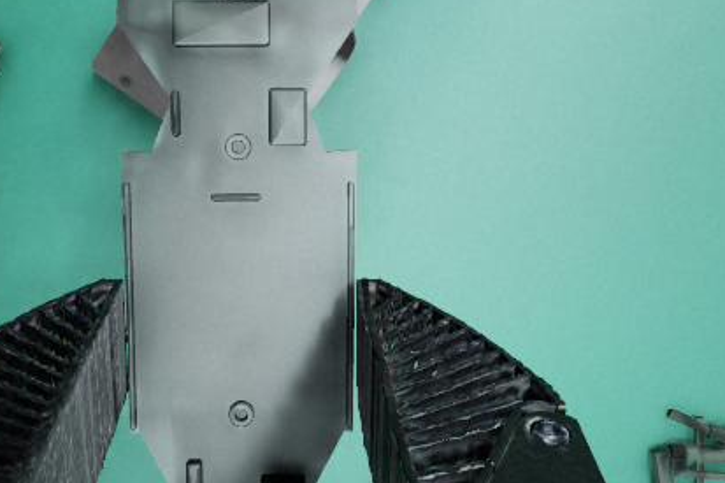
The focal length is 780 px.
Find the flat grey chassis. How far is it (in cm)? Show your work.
Position in the image: (227, 194)
Edges: (125, 262), (354, 262)
Size in the image = 354 - 125 = 229 px
Physical size ~ 4.6 cm
Depth = focal length * physical size / size in the image = 780 * 4.6 / 229 = 15.7 cm
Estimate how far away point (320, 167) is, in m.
0.15
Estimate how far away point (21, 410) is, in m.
0.11
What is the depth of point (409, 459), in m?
0.10
